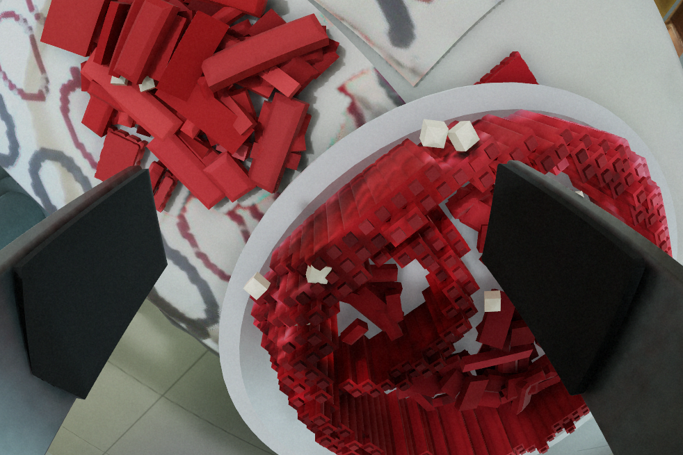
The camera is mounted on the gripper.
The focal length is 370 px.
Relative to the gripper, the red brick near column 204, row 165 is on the left.
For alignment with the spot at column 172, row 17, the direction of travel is left.
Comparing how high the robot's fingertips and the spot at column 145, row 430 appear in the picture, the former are higher.
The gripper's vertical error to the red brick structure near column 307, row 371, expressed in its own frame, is 9cm down.
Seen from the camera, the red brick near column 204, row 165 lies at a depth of 18cm.
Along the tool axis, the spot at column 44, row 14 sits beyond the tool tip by 10cm.
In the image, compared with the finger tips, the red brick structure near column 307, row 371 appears lower.
